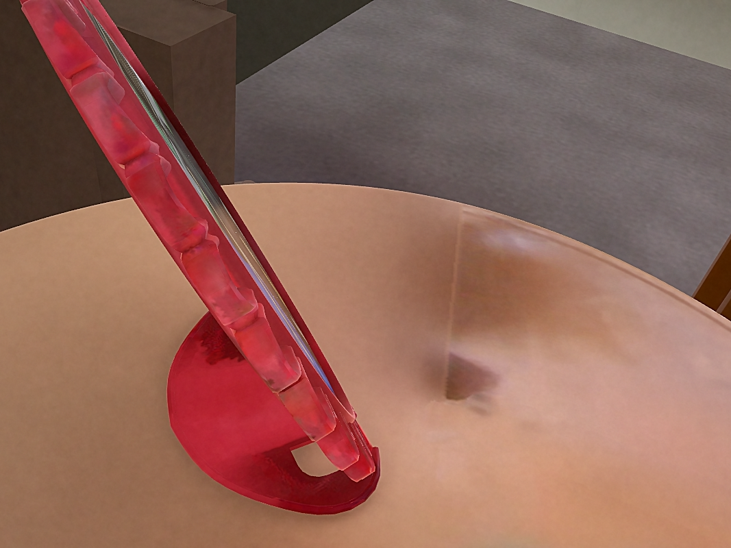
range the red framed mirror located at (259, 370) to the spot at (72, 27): 8 cm.
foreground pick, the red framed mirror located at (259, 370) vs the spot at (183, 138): The red framed mirror located at (259, 370).
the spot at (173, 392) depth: 33 cm.
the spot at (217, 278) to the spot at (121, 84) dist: 5 cm.
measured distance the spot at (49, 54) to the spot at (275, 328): 8 cm.
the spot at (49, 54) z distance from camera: 14 cm.
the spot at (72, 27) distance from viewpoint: 14 cm.
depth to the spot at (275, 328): 16 cm.
